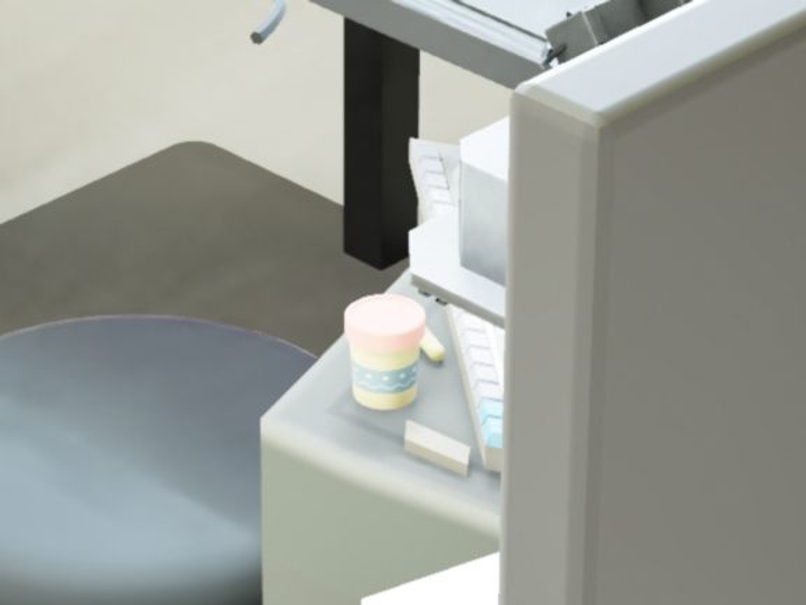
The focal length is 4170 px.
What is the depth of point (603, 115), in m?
0.889
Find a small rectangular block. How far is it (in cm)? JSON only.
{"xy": [428, 439], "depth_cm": 231.2}
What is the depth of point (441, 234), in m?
2.252
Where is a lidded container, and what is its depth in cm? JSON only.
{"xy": [375, 332], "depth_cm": 232.3}
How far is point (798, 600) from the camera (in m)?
1.017
